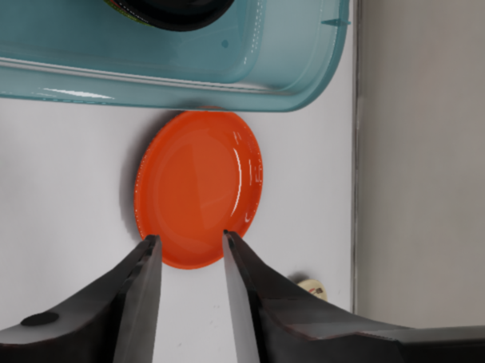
lateral correction for pixel (421, 112): Right
lateral correction for pixel (158, 343): Left
pixel (158, 343) forward offset from fingertips along the gripper's axis: 2.8 cm
pixel (421, 112) observed depth: 44.3 cm
